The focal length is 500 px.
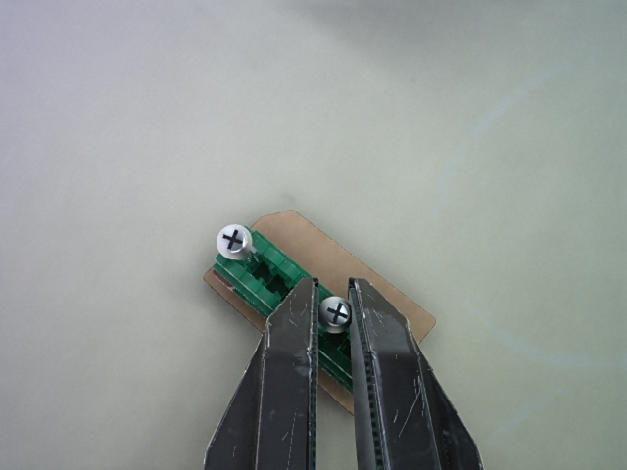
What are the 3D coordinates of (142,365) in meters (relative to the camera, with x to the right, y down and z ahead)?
(-0.044, 0.034, 0.127)

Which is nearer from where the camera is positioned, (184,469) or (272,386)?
(272,386)

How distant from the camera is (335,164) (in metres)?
0.141

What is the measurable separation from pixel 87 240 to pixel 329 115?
7.6cm

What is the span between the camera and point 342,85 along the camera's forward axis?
14.7 centimetres

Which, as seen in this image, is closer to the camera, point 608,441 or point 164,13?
point 608,441

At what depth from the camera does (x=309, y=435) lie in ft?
0.222

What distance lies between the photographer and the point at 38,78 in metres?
0.147

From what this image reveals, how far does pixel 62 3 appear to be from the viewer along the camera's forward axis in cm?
15.3

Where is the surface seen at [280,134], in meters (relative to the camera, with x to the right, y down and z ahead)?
(-0.009, -0.029, 0.143)

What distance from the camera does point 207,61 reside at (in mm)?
149

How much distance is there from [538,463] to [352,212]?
0.258 ft

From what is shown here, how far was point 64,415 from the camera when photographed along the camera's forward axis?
0.408ft

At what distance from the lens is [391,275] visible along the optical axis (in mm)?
134

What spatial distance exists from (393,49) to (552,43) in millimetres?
49

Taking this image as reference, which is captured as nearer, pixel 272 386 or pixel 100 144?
pixel 272 386

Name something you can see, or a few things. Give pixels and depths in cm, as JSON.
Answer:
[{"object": "silver screw", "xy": [231, 243], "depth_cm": 10.1}]

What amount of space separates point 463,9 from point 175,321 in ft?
0.416
